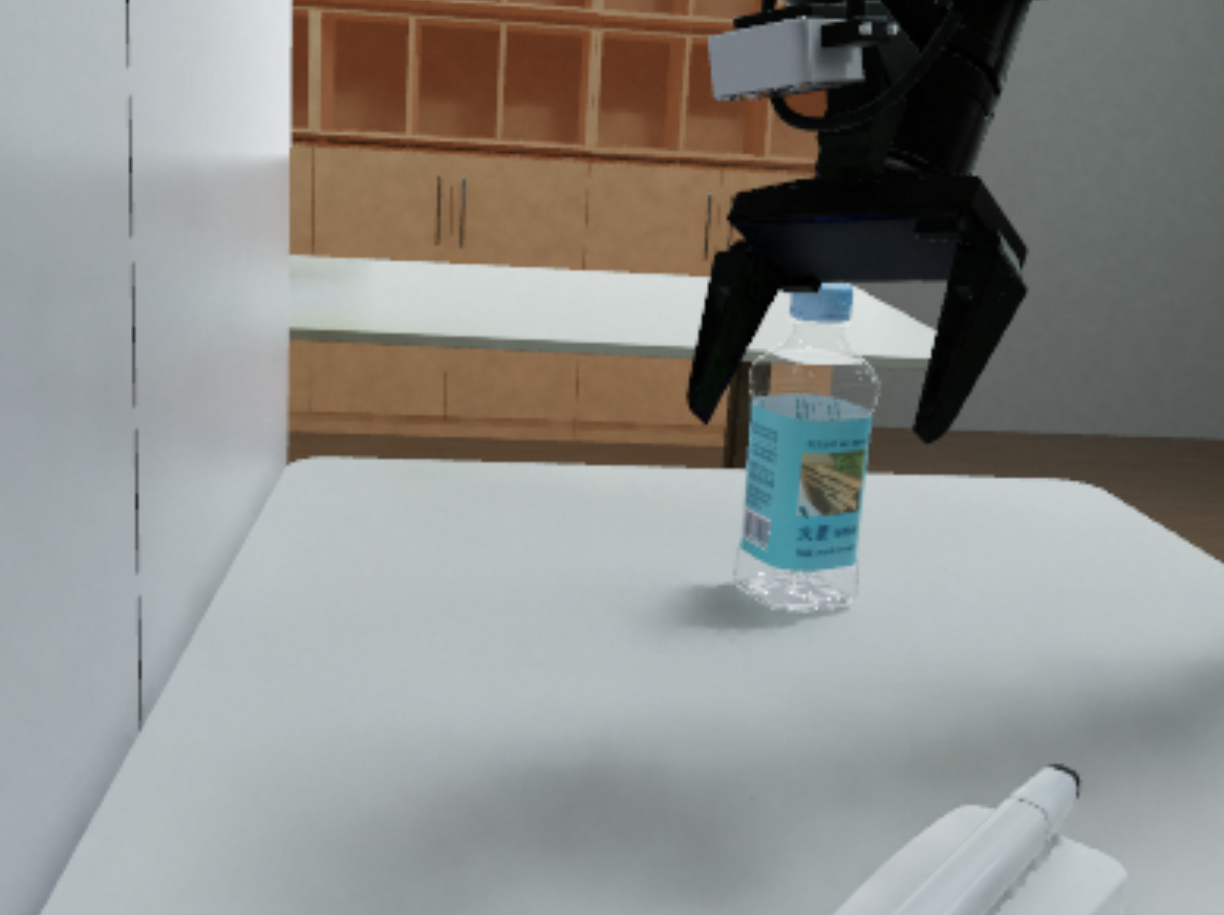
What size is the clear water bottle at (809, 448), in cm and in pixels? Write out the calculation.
Real span ~ 15.2 cm
Opposite edges: (796, 613), (819, 324)
Apparent span = sqrt((819 - 796)**2 + (613 - 324)**2) = 290 px
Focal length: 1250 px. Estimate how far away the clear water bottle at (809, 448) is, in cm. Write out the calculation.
Depth = focal length * real span / apparent span = 1250 * 15.2 / 290 = 65.5 cm
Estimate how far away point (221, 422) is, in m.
0.653
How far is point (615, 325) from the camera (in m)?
1.411
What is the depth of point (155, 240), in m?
0.503
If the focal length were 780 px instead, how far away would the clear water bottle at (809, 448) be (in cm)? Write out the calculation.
Depth = focal length * real span / apparent span = 780 * 15.2 / 290 = 40.9 cm
